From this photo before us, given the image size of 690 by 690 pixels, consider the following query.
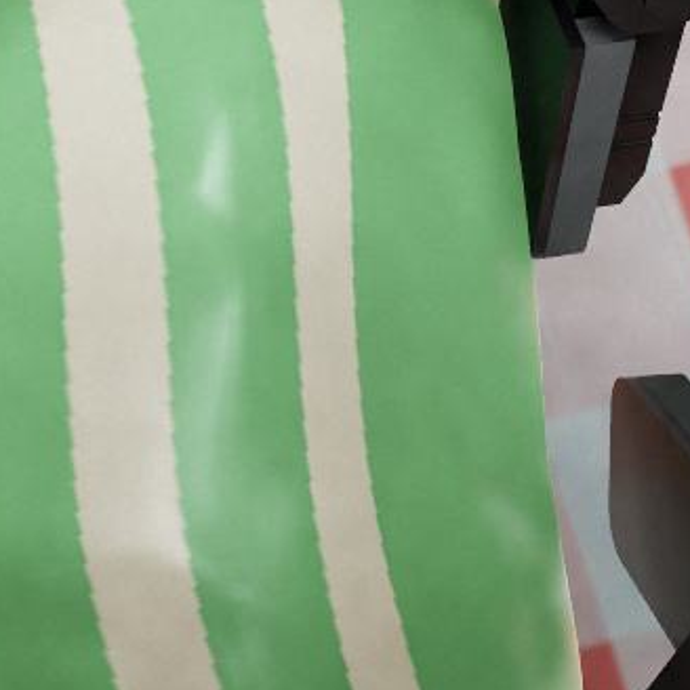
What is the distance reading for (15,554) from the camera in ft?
0.41

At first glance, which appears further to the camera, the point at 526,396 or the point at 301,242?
the point at 526,396

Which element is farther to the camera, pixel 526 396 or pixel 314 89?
pixel 526 396

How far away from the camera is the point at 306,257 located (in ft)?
0.41

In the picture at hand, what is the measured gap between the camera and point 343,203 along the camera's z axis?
0.418 feet

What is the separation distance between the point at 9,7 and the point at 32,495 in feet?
0.16

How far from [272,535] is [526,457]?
40mm

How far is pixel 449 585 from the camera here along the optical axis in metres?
0.13

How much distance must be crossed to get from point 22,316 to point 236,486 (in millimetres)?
26

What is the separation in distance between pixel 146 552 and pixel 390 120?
1.95 inches

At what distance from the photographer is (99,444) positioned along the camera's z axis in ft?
0.39

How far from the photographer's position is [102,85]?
0.395 feet

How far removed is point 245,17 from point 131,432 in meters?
0.04

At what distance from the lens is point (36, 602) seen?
122mm

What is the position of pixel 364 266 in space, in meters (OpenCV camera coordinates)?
(0.002, -0.008, 0.131)

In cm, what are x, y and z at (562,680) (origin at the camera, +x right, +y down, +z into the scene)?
(2.2, 3.5, 14.1)

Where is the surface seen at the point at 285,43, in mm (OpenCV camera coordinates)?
(-6, -29, 123)

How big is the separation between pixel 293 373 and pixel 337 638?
2.4cm

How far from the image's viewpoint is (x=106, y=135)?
0.12 m

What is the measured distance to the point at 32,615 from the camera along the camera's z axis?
0.12m
